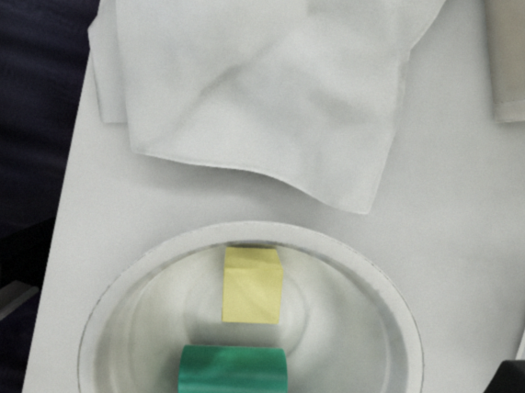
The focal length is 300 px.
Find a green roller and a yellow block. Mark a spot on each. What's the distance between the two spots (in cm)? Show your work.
Green roller: pixel (206, 372), depth ~ 16.5 cm
Yellow block: pixel (254, 304), depth ~ 15.0 cm
Difference in the image plane ~ 4.9 cm
Depth difference = 16.5 - 15.0 = 1.5 cm
Straight-line distance = sqrt(difference in the image plane**2 + depth difference**2) = sqrt(4.9**2 + 1.5**2) = 5.1 cm
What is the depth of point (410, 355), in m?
0.130
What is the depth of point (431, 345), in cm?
19.8
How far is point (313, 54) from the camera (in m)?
0.131
